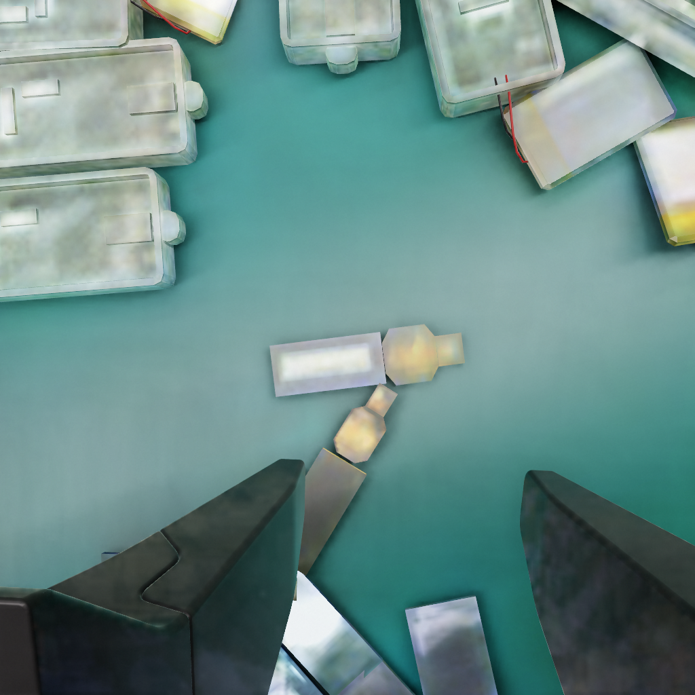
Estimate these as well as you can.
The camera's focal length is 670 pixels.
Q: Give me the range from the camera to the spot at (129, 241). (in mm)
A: 149 millimeters
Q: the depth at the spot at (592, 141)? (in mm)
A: 149 millimeters
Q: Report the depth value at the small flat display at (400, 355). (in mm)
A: 154 millimeters
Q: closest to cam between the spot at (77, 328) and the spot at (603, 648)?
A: The spot at (603, 648)
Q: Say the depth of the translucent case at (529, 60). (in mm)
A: 146 millimeters
